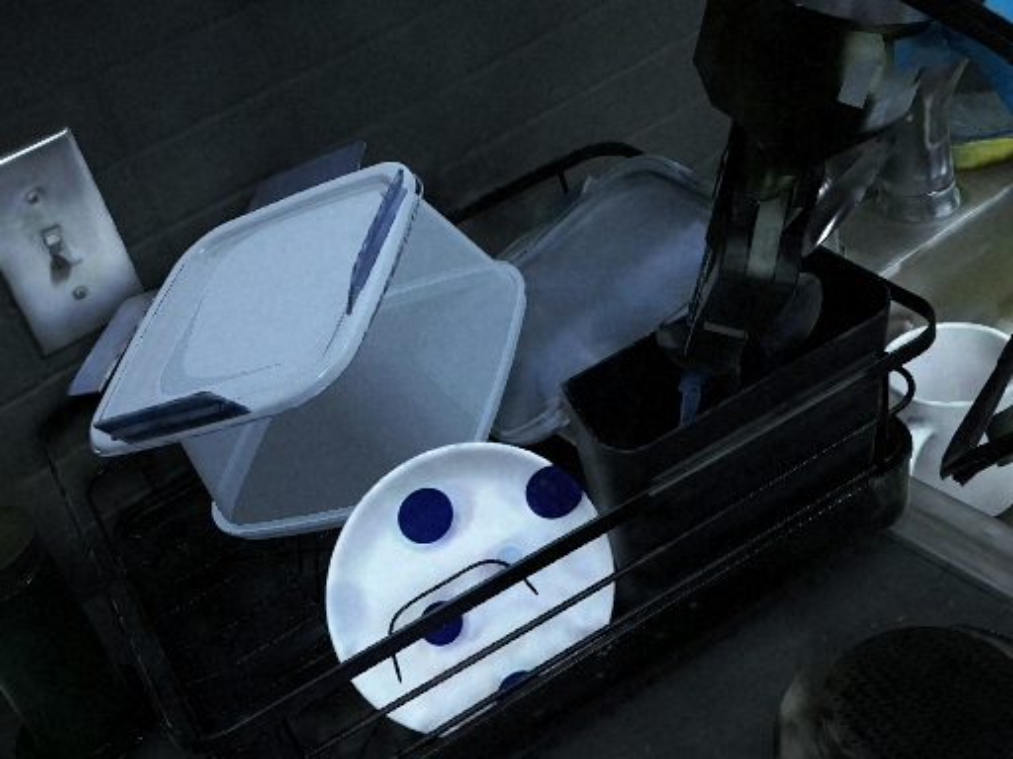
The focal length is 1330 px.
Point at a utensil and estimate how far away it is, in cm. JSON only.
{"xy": [853, 190], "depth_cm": 59.1}
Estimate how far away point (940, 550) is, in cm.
67.2
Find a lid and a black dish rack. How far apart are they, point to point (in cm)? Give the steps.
Lid: pixel (339, 252), depth ≈ 67.2 cm
Black dish rack: pixel (270, 629), depth ≈ 73.4 cm
Offset across the image ≈ 20.7 cm
Depth offset = 73.4 − 67.2 = 6.2 cm
Total distance = √(offset across the image² + depth offset²) = √(20.7² + 6.2²) = 21.6 cm
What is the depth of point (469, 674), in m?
0.627
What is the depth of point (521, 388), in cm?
69.4
